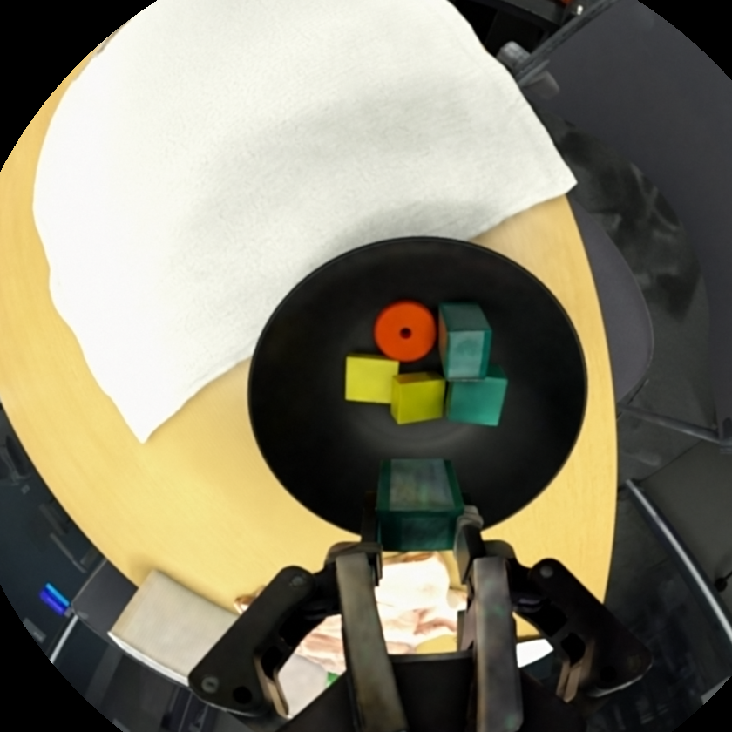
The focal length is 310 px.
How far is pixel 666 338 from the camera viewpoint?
103.4 centimetres

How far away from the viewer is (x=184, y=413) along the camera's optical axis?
0.772 ft

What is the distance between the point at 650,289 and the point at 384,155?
157.6 centimetres

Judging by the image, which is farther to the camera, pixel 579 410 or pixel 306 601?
pixel 579 410

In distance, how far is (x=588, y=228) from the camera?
0.334 metres

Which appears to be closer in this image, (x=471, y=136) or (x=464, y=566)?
(x=464, y=566)

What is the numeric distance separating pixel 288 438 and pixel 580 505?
0.276 m

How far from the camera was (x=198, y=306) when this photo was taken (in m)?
0.198

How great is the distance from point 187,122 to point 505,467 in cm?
33.3

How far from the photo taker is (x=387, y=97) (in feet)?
0.454

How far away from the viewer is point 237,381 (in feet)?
0.713

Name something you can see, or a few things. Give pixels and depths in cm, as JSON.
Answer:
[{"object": "orange ring block", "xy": [390, 325], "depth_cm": 17.6}, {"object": "green block", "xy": [410, 513], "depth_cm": 11.0}, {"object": "thick yellow block", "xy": [416, 403], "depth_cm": 18.0}, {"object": "white towel", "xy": [306, 48], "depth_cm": 12.7}, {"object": "teal-green block", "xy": [460, 359], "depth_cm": 15.2}]

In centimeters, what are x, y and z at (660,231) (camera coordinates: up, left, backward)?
(66.8, -135.5, -87.3)

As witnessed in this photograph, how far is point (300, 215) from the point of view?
0.171m

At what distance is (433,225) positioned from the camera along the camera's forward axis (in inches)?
6.45

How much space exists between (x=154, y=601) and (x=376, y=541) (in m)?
0.519

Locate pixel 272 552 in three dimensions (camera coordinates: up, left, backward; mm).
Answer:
(-205, 109, -290)

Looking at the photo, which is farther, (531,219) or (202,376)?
(202,376)
